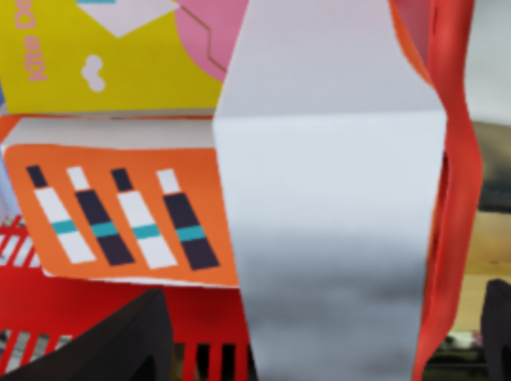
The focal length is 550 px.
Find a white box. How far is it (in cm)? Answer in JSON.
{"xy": [312, 283], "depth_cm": 9.7}
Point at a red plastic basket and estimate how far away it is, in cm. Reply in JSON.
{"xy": [12, 294], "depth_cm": 35.5}
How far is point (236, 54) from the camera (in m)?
0.10
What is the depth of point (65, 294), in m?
0.36
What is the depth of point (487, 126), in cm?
103.5
